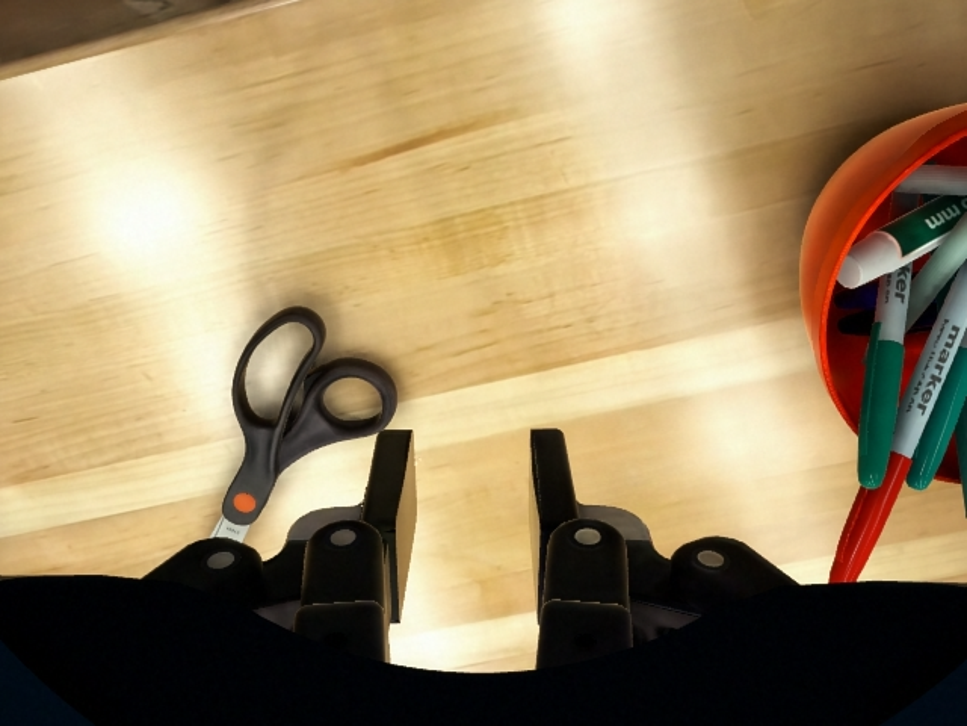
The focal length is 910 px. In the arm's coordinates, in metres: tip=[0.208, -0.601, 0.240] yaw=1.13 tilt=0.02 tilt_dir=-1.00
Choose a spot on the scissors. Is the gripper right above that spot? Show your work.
Scissors: at (245, 505)
Where the gripper would land: (481, 208)
Offset right in the picture ≈ -0.109 m
Offset up in the picture ≈ -0.137 m
Picture right, in the arm's axes = (cos(yaw), sin(yaw)) = (cos(1.13), sin(1.13)) = (0.427, 0.904)
Picture up, in the arm's axes = (-sin(yaw), cos(yaw)) = (-0.904, 0.427)
Move = offset right · picture right + offset up · picture up = -0.109 · (0.427, 0.904) + (-0.137) · (-0.904, 0.427) = (0.077, -0.157) m
Goal = tip + move = (0.208, -0.601) + (0.077, -0.157) = (0.285, -0.758) m
Length of the move = √(0.077² + (-0.157)²) = 0.175 m
Lined up (within 0.02 m)? 0.175 ≥ 0.02, so no
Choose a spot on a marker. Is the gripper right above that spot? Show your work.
Marker: at (893, 301)
Where the gripper would land: (481, 208)
Offset right in the picture ≈ 0.150 m
Offset up in the picture ≈ -0.019 m
Picture right, in the arm's axes = (cos(yaw), sin(yaw)) = (cos(1.13), sin(1.13)) = (0.427, 0.904)
Picture up, in the arm's axes = (-sin(yaw), cos(yaw)) = (-0.904, 0.427)
Move = offset right · picture right + offset up · picture up = 0.150 · (0.427, 0.904) + (-0.019) · (-0.904, 0.427) = (0.081, 0.127) m
Goal = tip + move = (0.208, -0.601) + (0.081, 0.127) = (0.289, -0.474) m
Length of the move = √(0.081² + 0.127²) = 0.151 m
Lined up (within 0.02 m)? 0.151 ≥ 0.02, so no
